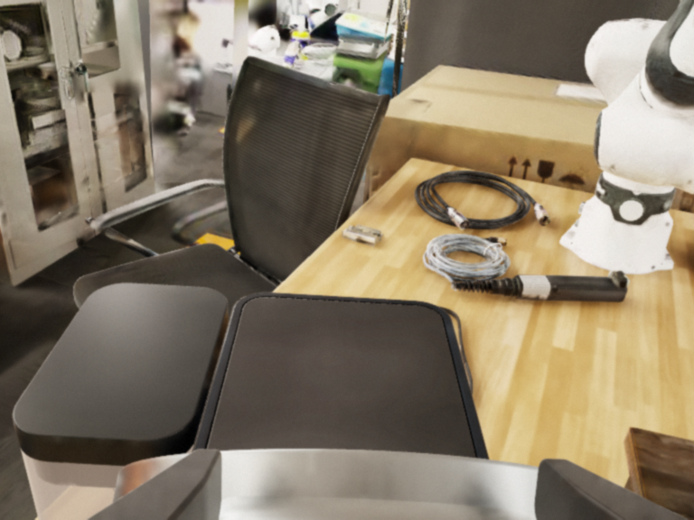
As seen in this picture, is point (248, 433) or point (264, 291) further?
point (264, 291)

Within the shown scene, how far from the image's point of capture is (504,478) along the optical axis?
0.369 feet

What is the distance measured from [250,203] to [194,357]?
3.875ft

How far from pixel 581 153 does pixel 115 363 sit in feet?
4.25

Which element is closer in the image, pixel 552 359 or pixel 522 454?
pixel 522 454

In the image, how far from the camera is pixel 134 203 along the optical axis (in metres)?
1.45

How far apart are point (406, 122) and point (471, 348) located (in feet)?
2.68

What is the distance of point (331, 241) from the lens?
1086 millimetres

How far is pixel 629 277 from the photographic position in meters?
1.04

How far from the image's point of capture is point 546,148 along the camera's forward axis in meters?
1.41

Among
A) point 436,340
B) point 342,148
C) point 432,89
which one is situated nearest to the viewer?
point 436,340

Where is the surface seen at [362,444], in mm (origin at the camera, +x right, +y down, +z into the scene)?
(6, 76, 255)

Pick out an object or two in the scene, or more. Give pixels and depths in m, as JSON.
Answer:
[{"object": "grey coiled cable", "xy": [457, 268], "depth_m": 0.980}, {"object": "black cylindrical handle", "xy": [614, 286], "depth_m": 0.954}, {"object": "black coiled cable", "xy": [463, 224], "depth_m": 1.161}]

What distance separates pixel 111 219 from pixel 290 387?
4.060ft

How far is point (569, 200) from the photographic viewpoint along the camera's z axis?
1325 millimetres

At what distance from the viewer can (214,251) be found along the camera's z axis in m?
1.52

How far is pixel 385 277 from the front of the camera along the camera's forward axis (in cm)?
98.9

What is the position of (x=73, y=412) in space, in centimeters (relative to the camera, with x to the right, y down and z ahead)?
(-11.5, 6.4, 25.9)
